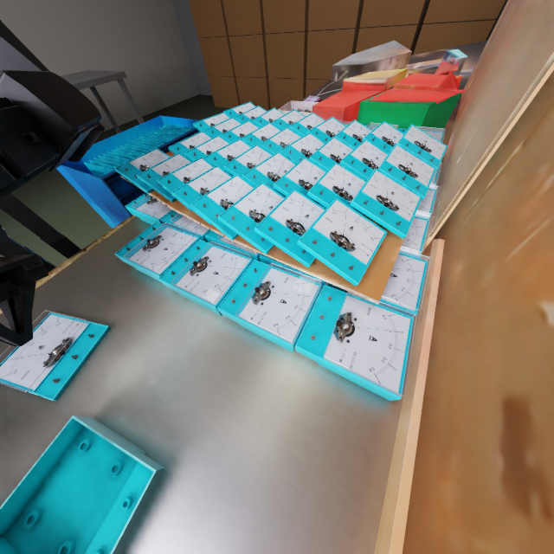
<question>Which has more distance from the camera: the ammeter at pixel [347, 342] or the green box at pixel [400, 112]?</question>
<answer>The green box</answer>
<question>Find which of the point at [99, 439] and the point at [63, 118] lies farther from the camera.</question>
<answer>The point at [63, 118]</answer>
<question>Please tell me the depth of the point at [15, 185] as seen from the camera.</question>
<answer>Approximately 9 in</answer>
